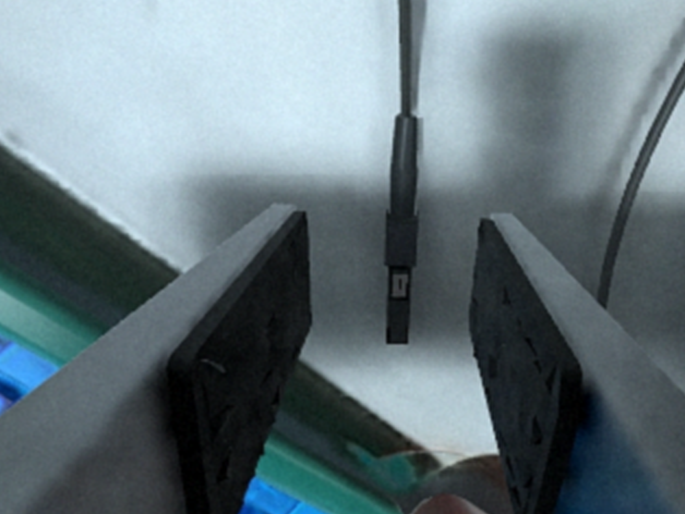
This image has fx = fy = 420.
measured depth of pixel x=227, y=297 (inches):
1.9
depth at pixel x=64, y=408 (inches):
1.3
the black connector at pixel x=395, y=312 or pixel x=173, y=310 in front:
pixel x=173, y=310
